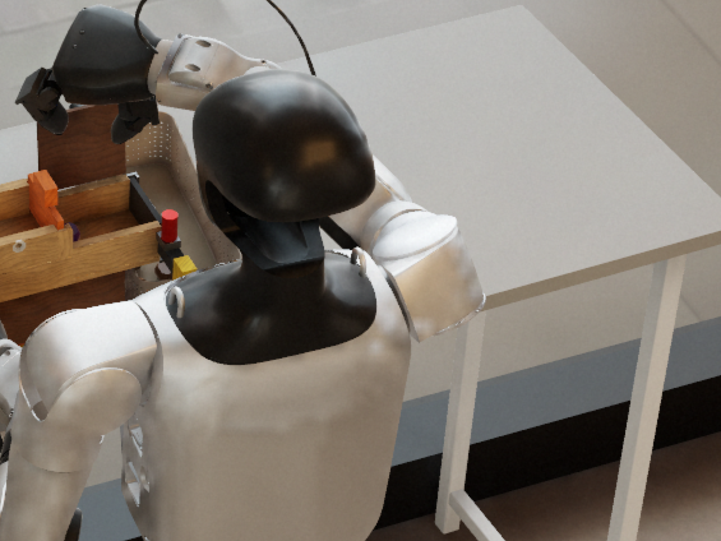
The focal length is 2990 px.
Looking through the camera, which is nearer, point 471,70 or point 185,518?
point 185,518

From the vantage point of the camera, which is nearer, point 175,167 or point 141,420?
point 141,420

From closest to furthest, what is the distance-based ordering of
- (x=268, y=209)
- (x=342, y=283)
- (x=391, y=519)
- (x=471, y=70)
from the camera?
1. (x=268, y=209)
2. (x=342, y=283)
3. (x=471, y=70)
4. (x=391, y=519)

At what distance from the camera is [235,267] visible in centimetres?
220.8

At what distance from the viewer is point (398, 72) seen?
3017mm

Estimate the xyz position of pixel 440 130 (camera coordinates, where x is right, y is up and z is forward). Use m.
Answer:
(0.079, 0.138, 2.947)

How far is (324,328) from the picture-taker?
218.2cm

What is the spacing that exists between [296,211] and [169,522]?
318 millimetres

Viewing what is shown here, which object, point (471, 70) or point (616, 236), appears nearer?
point (616, 236)

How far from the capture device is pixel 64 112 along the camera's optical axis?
257.6 centimetres

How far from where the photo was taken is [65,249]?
102.41 inches

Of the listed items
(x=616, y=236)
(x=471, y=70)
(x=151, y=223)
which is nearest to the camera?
(x=151, y=223)

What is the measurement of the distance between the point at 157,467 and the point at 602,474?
4.990ft

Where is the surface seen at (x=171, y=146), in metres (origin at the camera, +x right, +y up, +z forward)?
(-0.180, 0.119, 2.852)

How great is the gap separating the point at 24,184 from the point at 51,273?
3.35 inches

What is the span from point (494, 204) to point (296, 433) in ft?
2.261

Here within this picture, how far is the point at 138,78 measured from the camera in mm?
2485

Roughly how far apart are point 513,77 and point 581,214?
0.224 m

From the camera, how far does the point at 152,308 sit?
2194mm

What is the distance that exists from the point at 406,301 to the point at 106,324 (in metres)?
0.229

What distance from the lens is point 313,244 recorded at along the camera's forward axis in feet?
7.098

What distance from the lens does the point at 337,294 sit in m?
2.194

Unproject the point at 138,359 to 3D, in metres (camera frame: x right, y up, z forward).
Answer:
(-0.161, -0.064, 2.169)
